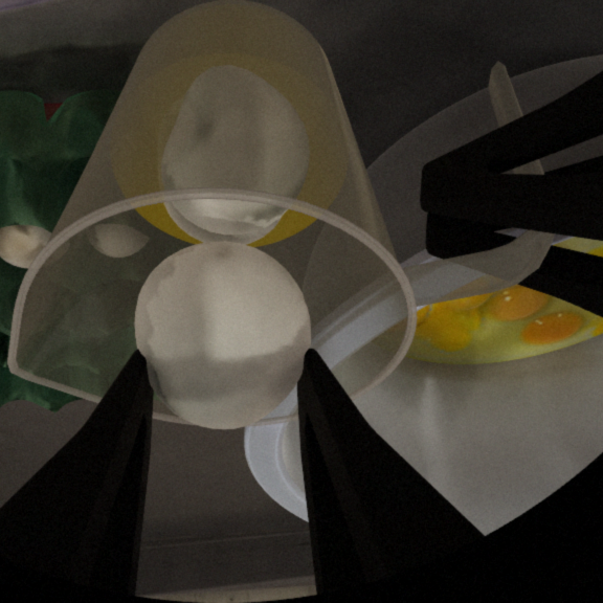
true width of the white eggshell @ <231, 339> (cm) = 4
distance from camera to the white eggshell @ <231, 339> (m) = 0.12
